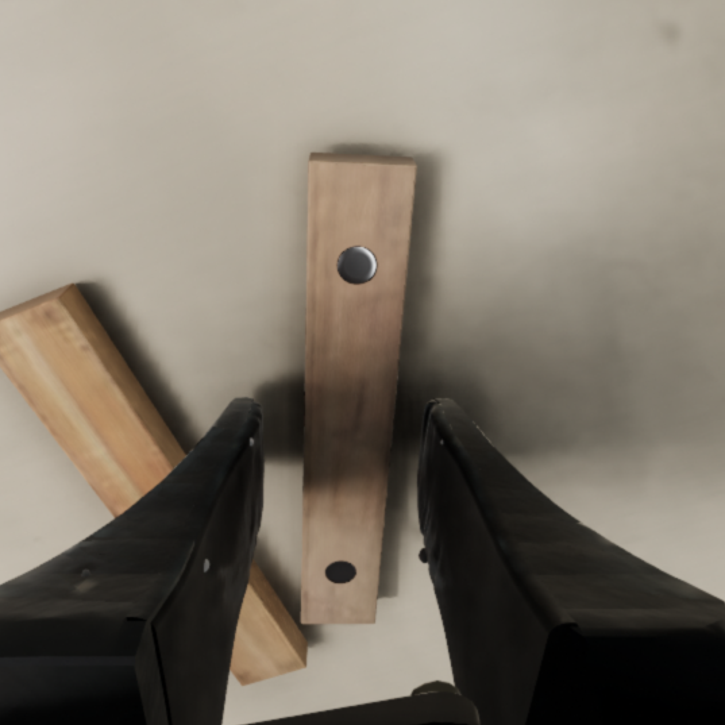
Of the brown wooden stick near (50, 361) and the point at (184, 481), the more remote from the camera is the brown wooden stick near (50, 361).
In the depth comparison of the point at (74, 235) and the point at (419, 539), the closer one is the point at (74, 235).
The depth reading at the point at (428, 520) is 12 centimeters.
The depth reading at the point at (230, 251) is 11 centimeters.
